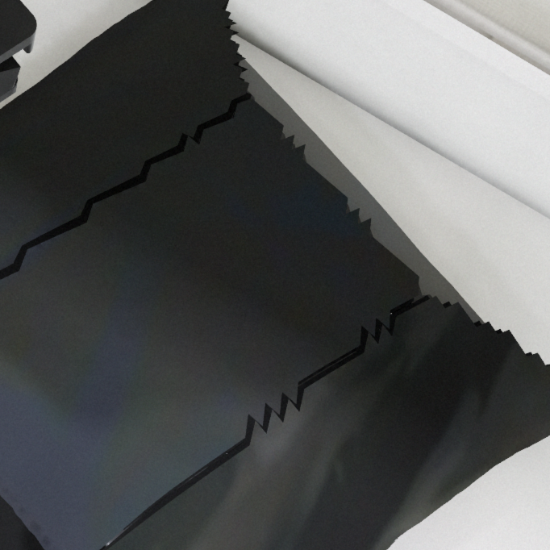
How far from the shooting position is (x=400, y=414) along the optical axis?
0.818 metres

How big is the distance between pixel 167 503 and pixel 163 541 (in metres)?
0.017

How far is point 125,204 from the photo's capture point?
80.9 cm

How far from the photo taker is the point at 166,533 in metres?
0.761

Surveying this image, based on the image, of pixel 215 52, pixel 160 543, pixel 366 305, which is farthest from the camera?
pixel 215 52

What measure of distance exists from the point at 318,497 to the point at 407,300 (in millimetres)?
99

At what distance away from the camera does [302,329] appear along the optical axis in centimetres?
80.3

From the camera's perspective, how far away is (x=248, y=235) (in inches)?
32.11

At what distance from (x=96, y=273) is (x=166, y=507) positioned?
0.359 ft

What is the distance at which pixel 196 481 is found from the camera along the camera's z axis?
30.48 inches

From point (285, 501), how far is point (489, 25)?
0.274 meters

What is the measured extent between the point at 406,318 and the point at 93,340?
14.4 cm

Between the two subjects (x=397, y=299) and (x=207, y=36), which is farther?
(x=207, y=36)

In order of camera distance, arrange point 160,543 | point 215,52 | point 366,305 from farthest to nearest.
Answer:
point 215,52 > point 366,305 > point 160,543

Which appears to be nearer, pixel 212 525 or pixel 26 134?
pixel 212 525

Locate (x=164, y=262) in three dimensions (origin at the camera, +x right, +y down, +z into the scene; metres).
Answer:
(-0.049, -0.006, 0.802)

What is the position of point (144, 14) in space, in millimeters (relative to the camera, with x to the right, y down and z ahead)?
(-66, -131, 909)

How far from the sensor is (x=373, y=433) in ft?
2.661

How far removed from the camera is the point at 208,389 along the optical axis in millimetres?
783

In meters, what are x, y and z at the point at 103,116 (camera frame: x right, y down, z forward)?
(-0.081, -0.075, 0.848)

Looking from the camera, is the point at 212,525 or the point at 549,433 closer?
the point at 212,525

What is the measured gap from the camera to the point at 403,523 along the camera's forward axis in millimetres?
825

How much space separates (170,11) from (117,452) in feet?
0.816
